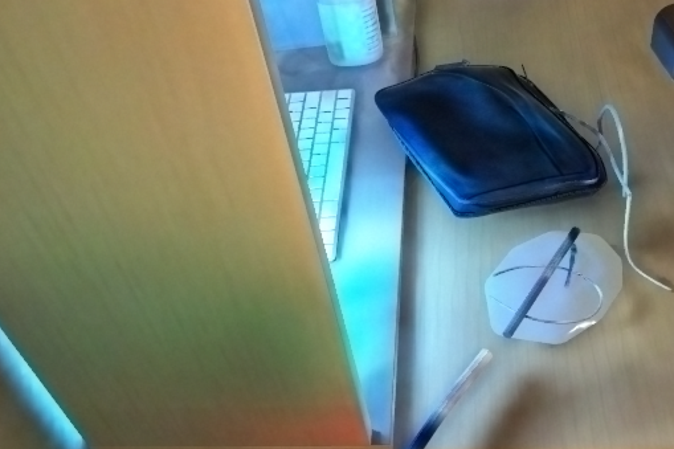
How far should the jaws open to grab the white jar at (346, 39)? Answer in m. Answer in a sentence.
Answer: The real width of the white jar at (346, 39) is roughly 0.065 meters.
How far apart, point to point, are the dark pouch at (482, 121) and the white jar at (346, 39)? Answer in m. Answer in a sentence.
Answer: A string stretched from the dark pouch at (482, 121) to the white jar at (346, 39) would measure 0.250 meters.
